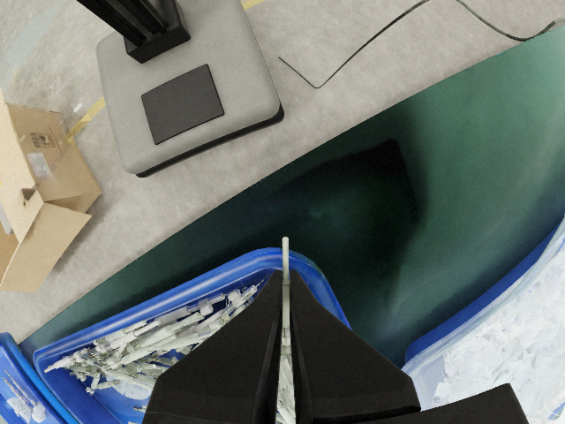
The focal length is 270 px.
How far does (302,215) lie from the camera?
0.453 feet

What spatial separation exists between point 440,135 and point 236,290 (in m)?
0.14

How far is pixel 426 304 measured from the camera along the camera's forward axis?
0.482 ft

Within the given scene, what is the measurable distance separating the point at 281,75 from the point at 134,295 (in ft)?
2.63

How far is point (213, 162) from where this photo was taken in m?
0.82

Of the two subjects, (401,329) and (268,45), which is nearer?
(401,329)

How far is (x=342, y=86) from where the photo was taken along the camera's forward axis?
784 mm

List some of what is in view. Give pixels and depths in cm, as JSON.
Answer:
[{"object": "white rod", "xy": [131, 357], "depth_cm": 11.9}]

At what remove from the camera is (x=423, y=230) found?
140 mm

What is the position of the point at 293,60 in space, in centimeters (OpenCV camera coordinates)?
(3.5, -48.4, 77.1)

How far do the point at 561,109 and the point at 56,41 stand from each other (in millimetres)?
1534

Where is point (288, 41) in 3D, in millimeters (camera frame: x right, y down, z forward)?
(19, -557, 759)

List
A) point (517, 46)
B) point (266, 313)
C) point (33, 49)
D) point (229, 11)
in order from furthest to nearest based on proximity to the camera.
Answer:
point (33, 49), point (229, 11), point (517, 46), point (266, 313)

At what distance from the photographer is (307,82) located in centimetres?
78.3

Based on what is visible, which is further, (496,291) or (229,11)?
(229,11)

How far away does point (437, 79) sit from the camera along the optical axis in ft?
2.54

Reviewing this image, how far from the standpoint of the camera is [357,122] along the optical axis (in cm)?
80.2
